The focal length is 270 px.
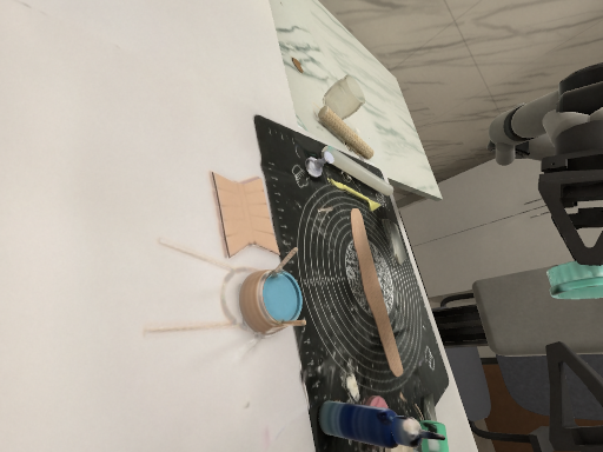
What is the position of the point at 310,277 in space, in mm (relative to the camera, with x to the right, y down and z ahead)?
(12, 71, 380)

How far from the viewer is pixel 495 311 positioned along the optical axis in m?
0.62

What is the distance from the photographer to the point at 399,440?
0.806ft

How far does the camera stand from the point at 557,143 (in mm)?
297

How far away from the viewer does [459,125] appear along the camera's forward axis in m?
1.78

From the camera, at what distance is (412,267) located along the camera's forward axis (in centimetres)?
63.0

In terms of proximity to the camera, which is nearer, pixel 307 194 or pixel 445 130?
pixel 307 194

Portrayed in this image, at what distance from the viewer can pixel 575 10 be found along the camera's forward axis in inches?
43.36

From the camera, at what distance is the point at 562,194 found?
0.836ft

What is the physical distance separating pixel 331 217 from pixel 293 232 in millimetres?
104

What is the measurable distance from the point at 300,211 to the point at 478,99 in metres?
1.66

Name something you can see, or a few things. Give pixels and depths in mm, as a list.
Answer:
- blue bottle (336, 418): 290 mm
- whitish rolling pin (345, 165): 524 mm
- beige textured roller (357, 143): 627 mm
- beige textured strip (371, 277): 485 mm
- round brown container (271, 304): 286 mm
- teal scalloped cutter (571, 279): 246 mm

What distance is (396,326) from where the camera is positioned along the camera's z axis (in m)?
0.49

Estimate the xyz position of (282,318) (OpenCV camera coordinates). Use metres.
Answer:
(-0.020, 0.097, 0.289)

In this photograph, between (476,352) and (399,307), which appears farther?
(476,352)

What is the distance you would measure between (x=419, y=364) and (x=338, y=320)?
23.3cm

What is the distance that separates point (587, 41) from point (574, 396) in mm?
1615

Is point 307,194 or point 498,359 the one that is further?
point 498,359
